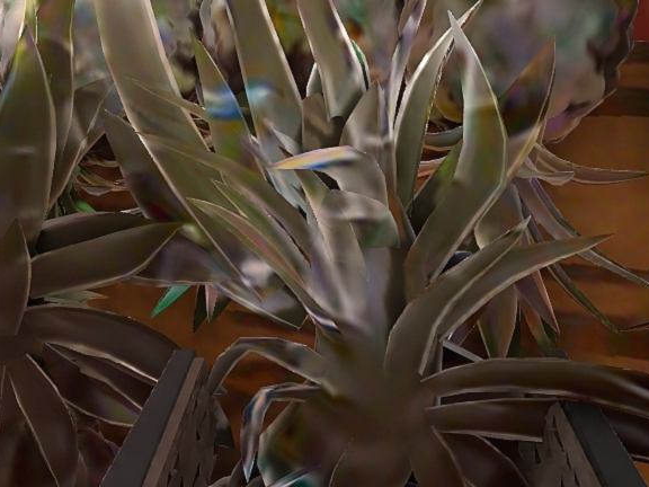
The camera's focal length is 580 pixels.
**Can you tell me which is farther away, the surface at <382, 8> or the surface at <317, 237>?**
the surface at <382, 8>

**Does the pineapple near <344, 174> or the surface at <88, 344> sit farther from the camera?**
the surface at <88, 344>

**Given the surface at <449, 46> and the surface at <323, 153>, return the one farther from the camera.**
the surface at <449, 46>

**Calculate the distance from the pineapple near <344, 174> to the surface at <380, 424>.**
47 millimeters

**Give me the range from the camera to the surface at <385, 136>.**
111 millimeters

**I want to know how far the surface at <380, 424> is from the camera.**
106 millimeters

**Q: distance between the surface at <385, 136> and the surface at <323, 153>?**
27 millimeters

